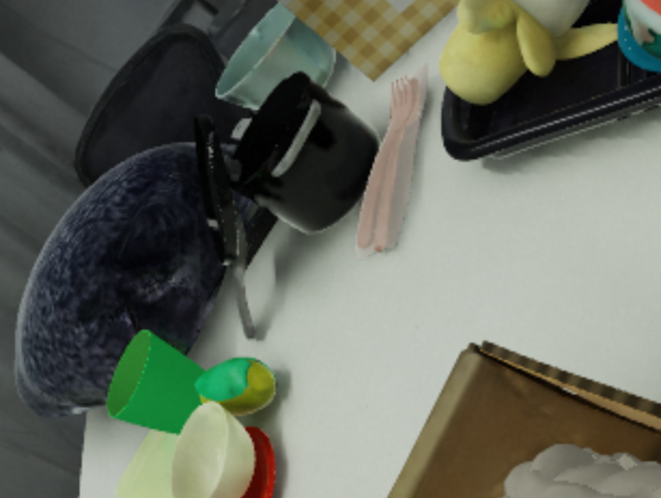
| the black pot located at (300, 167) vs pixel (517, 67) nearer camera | pixel (517, 67) |
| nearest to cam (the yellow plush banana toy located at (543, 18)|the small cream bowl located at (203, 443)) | yellow plush banana toy |
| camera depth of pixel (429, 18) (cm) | 54.1 |
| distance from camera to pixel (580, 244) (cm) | 28.6 |
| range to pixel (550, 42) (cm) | 33.8 |
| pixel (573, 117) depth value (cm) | 29.1 |
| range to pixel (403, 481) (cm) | 14.8 |
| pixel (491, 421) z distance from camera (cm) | 15.3 |
